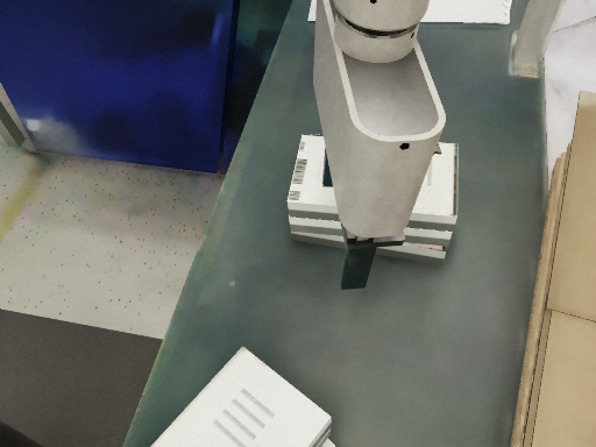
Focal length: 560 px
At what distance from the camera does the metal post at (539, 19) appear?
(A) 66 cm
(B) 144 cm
(A)
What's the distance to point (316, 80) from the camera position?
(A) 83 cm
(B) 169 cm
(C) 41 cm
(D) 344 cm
(C)
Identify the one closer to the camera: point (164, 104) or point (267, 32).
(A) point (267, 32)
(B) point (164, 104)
(A)
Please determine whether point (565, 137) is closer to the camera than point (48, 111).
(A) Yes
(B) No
(A)
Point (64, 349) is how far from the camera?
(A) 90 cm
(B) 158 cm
(A)
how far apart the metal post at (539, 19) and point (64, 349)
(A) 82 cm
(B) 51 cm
(A)
